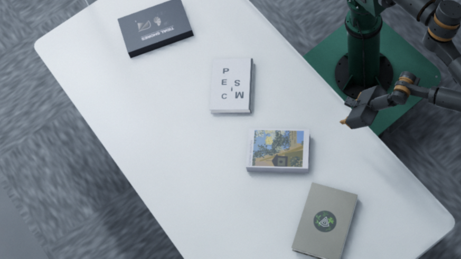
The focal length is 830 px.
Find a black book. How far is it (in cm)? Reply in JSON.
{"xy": [144, 38], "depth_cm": 325.6}
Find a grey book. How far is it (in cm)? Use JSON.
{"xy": [323, 242], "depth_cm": 275.4}
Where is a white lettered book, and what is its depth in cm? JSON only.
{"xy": [226, 74], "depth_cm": 313.0}
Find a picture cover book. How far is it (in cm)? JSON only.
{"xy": [287, 145], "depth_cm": 293.7}
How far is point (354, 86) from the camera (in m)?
3.568
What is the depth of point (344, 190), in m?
2.870
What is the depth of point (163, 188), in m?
2.974
